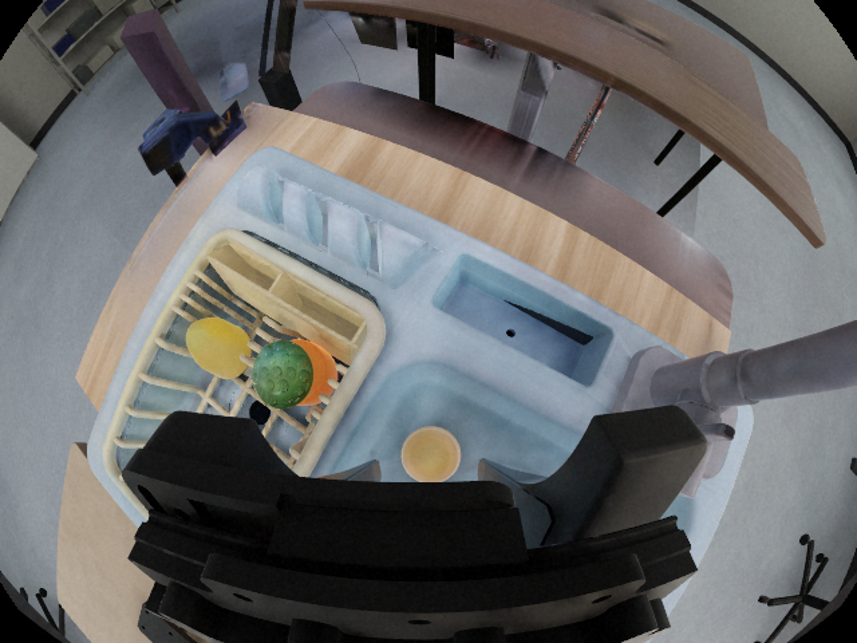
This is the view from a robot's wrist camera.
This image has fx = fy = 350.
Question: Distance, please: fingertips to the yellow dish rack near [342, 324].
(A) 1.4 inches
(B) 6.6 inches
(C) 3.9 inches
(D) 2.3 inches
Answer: C

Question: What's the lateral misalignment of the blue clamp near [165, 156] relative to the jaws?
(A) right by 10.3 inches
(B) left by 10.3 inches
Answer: B

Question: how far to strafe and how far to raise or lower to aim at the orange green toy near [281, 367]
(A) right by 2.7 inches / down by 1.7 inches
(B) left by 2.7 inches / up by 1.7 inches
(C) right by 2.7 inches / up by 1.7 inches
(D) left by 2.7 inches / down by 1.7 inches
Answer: B

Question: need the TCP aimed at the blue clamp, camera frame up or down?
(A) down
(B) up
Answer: B

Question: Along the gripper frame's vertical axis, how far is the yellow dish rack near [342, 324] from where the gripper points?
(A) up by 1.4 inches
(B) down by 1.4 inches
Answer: A

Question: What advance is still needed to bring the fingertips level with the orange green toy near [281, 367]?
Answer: 0.8 inches

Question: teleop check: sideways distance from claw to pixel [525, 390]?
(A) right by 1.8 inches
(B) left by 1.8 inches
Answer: A

